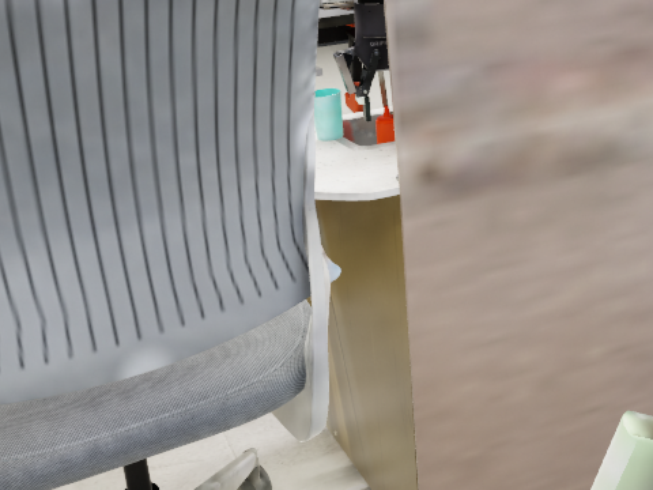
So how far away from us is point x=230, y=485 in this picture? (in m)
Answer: 1.33
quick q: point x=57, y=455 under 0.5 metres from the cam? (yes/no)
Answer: No.
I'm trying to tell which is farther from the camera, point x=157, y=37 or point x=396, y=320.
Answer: point x=396, y=320
